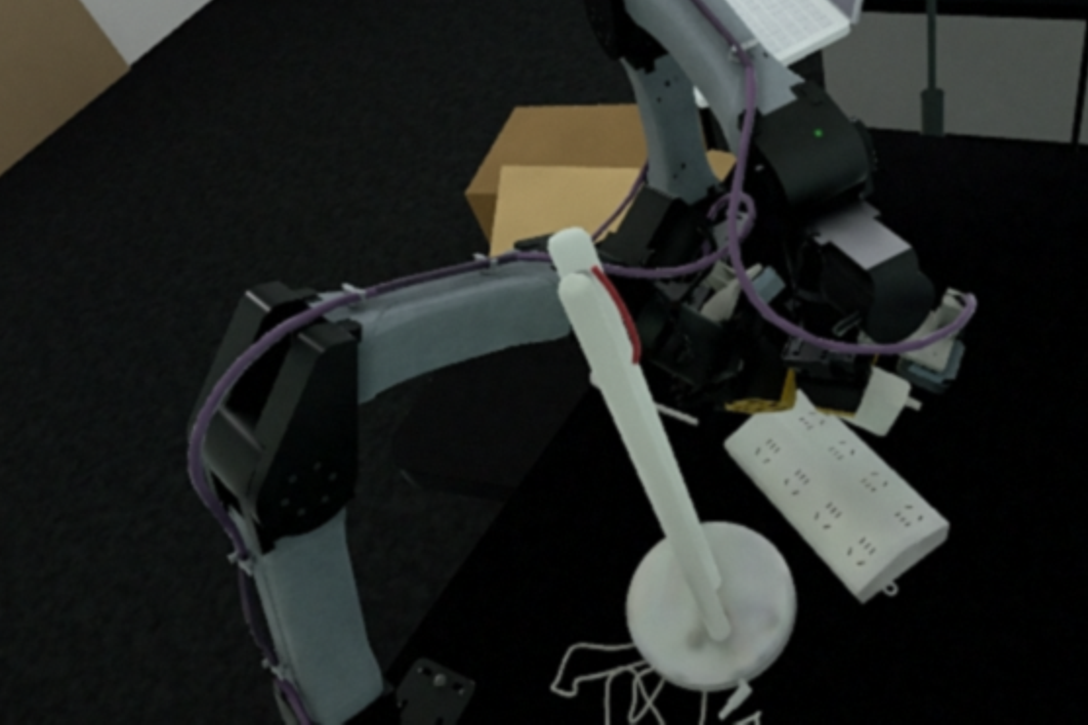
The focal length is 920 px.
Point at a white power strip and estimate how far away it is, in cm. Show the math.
Pixel: (815, 456)
Opposite edges: (797, 531), (874, 453)
Size in the image = √((874 - 797)² + (531 - 453)²) = 110 px
Real size ≈ 10.6 cm
Distance = focal length × real size / size in the image = 920 × 10.6 / 110 = 88.7 cm
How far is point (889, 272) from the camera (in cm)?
60.1
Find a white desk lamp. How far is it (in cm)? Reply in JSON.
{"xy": [676, 604], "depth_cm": 81.7}
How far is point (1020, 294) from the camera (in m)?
0.990
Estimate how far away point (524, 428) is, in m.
1.311
